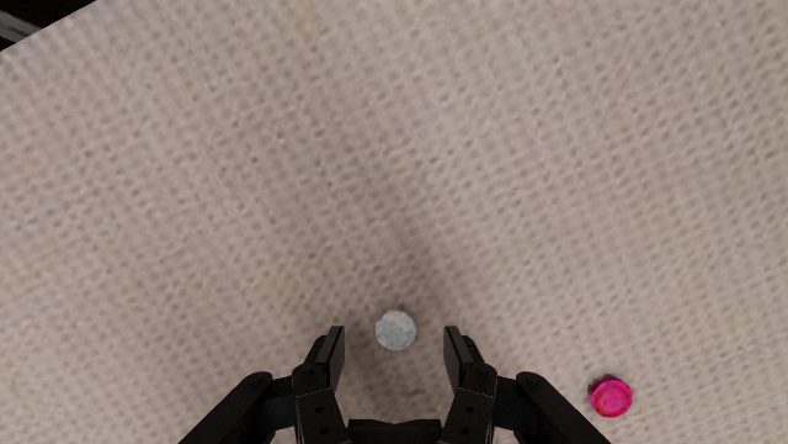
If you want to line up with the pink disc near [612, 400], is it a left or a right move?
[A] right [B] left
[A]

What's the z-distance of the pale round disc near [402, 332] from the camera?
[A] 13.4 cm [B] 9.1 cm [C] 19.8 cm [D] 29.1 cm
[C]

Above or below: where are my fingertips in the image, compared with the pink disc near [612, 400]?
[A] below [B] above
[B]

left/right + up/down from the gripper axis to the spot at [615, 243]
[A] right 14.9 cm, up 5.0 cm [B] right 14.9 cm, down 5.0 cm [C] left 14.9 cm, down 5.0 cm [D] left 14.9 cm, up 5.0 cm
[A]

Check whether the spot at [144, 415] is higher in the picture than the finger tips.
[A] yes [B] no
[B]

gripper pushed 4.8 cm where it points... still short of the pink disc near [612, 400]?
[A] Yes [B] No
[B]

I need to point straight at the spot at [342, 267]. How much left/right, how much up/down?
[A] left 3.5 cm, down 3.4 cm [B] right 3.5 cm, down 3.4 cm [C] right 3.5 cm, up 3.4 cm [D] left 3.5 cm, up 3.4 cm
[D]

